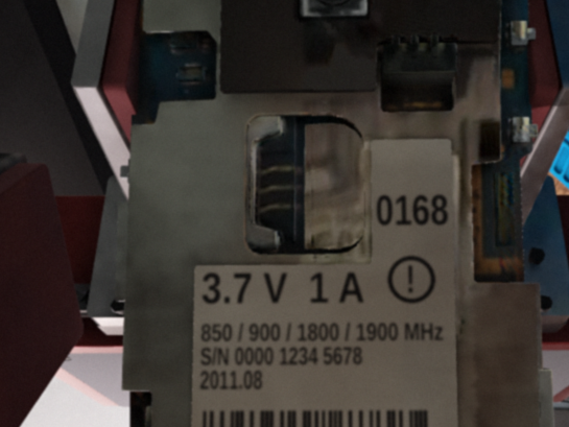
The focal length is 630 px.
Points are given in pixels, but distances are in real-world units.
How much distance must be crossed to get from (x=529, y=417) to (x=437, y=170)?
3.3 cm

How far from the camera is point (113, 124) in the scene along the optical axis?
3.62 inches

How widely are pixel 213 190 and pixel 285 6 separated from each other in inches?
1.04

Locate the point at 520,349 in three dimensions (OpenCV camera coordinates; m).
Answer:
(0.030, 0.017, 0.077)

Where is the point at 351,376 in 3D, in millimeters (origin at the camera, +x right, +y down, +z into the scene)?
(8, 21, 78)

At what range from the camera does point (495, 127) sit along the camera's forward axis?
0.270ft

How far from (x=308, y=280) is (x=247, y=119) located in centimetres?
2.3

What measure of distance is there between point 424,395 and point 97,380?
136 millimetres

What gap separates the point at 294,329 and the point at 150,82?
0.130 feet

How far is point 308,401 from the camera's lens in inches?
3.09

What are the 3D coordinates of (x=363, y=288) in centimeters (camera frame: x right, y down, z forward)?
(1.0, 1.0, 8.0)

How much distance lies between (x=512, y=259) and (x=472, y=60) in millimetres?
27

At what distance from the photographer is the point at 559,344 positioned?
149 mm

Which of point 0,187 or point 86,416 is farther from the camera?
point 86,416

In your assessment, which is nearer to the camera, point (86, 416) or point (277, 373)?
point (277, 373)

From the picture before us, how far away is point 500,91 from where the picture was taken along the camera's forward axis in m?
0.086

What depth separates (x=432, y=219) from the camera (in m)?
0.081

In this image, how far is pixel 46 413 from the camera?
786 millimetres

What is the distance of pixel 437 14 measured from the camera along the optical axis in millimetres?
85

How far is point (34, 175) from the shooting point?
0.241ft
